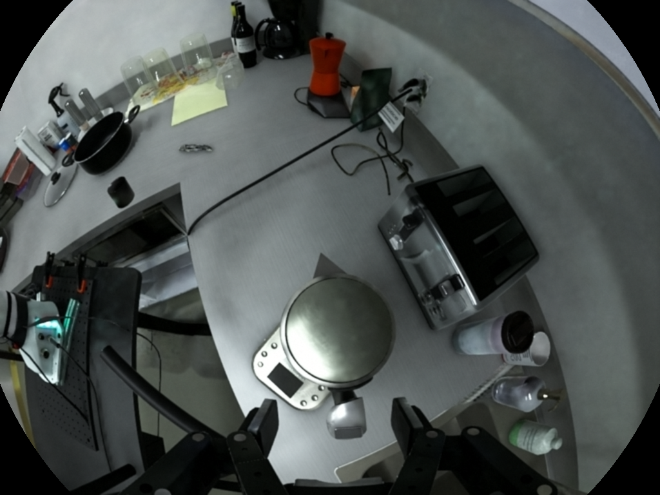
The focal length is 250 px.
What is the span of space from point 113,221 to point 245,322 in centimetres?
53.9

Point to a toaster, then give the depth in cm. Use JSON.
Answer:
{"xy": [475, 229], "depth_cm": 35.8}

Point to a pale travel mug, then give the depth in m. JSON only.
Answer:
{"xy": [485, 339], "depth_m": 0.346}

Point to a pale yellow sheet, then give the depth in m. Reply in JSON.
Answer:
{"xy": [207, 98], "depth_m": 0.712}

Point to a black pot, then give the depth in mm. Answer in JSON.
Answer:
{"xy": [99, 156], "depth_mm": 501}

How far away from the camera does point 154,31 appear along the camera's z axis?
0.569 m

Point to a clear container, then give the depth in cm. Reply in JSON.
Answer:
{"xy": [191, 57], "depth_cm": 62.4}

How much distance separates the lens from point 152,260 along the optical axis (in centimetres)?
83.7

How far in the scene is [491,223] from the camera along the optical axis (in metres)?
0.365

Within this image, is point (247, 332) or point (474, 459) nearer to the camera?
point (474, 459)

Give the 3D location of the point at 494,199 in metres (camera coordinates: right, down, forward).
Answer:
(0.334, -0.098, 0.418)

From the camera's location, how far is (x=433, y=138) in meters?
0.551

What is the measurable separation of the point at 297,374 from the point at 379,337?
260 millimetres

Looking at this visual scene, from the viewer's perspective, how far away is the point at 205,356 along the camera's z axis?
1209 millimetres

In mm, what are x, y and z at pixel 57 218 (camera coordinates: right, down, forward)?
(-1012, -109, 502)

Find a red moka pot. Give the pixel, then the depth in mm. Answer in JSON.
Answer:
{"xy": [332, 48], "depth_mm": 505}

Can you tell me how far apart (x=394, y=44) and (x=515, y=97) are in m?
0.384

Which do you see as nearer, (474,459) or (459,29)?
(474,459)

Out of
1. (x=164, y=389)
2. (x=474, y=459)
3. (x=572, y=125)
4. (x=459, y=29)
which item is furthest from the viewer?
(x=164, y=389)

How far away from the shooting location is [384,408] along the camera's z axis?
404 mm

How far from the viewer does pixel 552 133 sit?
10.29 inches

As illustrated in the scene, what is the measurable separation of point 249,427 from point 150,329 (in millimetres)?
1026

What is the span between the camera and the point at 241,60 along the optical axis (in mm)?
765
